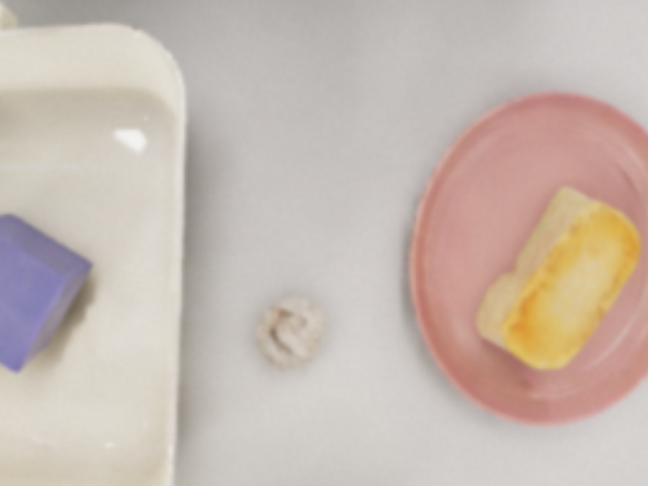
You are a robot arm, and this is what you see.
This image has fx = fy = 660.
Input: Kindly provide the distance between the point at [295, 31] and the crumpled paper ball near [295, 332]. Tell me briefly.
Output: Around 171 millimeters.
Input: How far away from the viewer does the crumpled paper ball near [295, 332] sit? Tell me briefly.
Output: Maybe 356 millimeters.
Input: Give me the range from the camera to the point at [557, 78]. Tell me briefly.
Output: About 394 millimeters from the camera.
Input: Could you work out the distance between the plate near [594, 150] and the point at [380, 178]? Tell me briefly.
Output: Just about 141 millimeters.
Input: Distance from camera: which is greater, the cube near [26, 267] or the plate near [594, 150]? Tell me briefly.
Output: The plate sits farther back.
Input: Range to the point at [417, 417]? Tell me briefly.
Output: Estimated at 401 millimeters.
